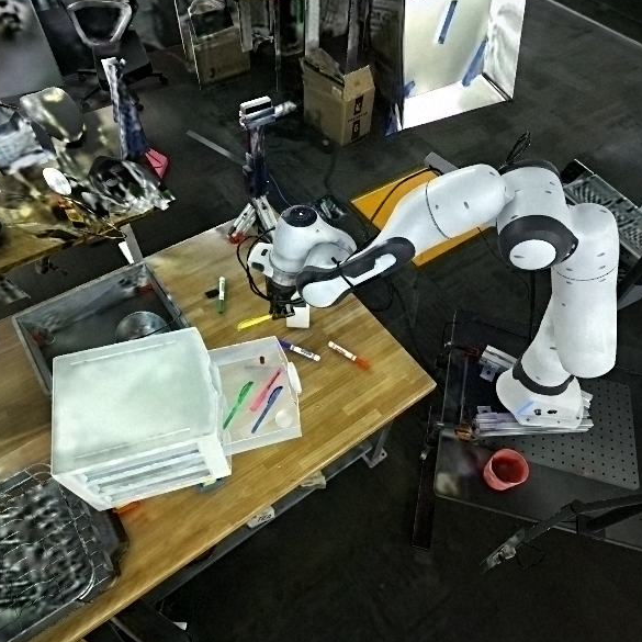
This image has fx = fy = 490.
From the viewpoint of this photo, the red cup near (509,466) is 4.0 feet away.
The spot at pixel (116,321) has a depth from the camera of 4.8 feet.
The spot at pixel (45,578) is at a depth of 3.5 feet.
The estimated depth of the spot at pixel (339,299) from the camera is 3.1 feet.
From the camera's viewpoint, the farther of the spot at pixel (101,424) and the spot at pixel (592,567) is the spot at pixel (592,567).
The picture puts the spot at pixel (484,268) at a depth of 8.7 feet.
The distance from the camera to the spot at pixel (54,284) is 8.1 feet.
